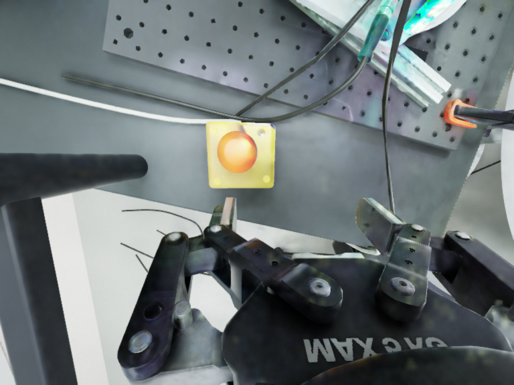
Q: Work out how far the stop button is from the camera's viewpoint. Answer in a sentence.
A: In camera coordinates, the stop button has a depth of 20.8 centimeters.
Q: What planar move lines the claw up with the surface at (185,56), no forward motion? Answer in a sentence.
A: The in-plane displacement between the gripper axis and the surface at (185,56) amounts to 10.6 centimeters to the left and 11.4 centimeters up.
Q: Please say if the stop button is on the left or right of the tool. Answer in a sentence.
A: With the gripper as reference, the stop button sits to the left.
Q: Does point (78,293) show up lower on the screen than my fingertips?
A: Yes.
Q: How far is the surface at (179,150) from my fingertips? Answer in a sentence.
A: The Euclidean distance from the gripper fingertips to the surface at (179,150) is 18.7 centimeters.
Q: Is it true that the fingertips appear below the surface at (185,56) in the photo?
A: Yes.
